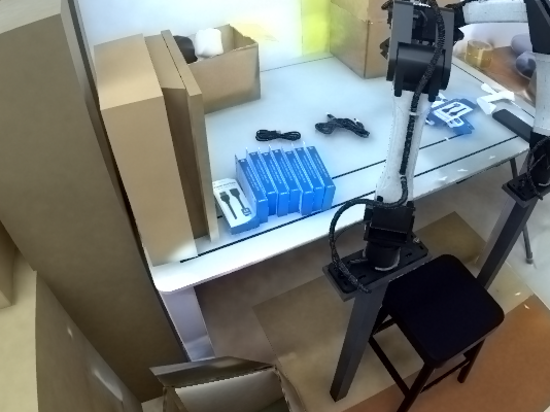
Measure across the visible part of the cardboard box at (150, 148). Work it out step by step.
Real size ≈ 9.3 cm
Edge pixels: (115, 158), (172, 143)
Size in pixels = sqrt((172 - 115)^2 + (158 - 143)^2) = 59 px
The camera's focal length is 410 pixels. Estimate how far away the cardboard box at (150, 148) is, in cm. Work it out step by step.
Depth = focal length * real size / size in pixels = 410 * 9.3 / 59 = 64.6 cm
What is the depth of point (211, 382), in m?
0.980
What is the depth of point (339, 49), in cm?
141.7
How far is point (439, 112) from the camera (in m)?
1.152
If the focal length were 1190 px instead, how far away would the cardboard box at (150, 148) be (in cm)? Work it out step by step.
Depth = focal length * real size / size in pixels = 1190 * 9.3 / 59 = 187.6 cm
